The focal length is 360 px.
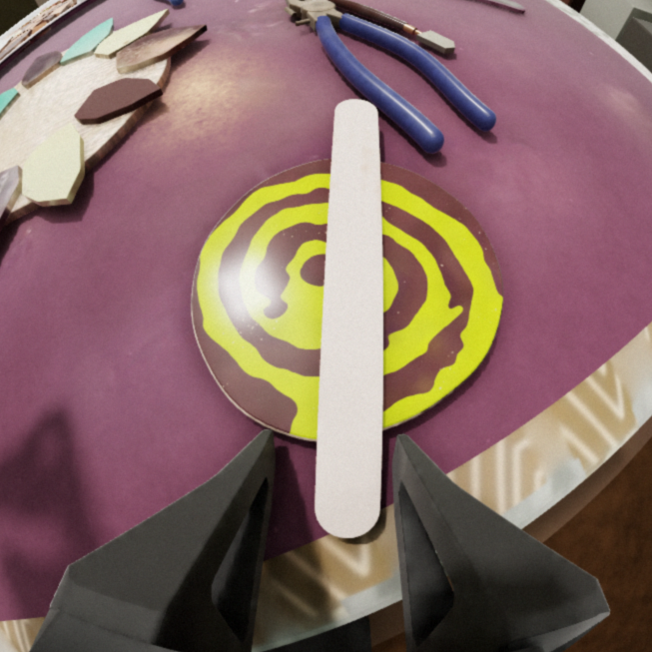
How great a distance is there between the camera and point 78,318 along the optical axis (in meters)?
0.132

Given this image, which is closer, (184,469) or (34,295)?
(184,469)

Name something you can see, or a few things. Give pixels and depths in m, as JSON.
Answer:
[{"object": "pale green petal tile", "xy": [116, 46], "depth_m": 0.181}, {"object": "brown petal tile", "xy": [157, 42], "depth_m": 0.176}, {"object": "blue handled pliers", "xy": [412, 119], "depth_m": 0.142}, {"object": "white nail file", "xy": [356, 163], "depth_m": 0.135}]

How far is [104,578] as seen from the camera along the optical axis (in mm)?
37

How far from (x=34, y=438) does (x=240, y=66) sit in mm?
225

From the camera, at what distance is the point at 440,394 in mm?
112

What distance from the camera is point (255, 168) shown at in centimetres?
15.1

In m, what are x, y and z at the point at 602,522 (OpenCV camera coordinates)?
(0.784, 0.558, 0.718)

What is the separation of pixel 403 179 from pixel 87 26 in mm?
395

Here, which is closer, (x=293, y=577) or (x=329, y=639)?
(x=293, y=577)

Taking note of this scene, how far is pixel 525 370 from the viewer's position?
121 mm

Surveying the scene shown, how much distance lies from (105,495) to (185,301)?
0.269 ft

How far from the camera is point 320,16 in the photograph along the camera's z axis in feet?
0.576

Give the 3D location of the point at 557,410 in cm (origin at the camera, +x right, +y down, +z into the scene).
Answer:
(8.9, 3.2, 11.8)

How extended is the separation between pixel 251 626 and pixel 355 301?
0.103m

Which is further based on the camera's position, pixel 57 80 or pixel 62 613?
pixel 57 80

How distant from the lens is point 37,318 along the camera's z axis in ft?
0.435

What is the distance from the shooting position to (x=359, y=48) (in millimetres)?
182
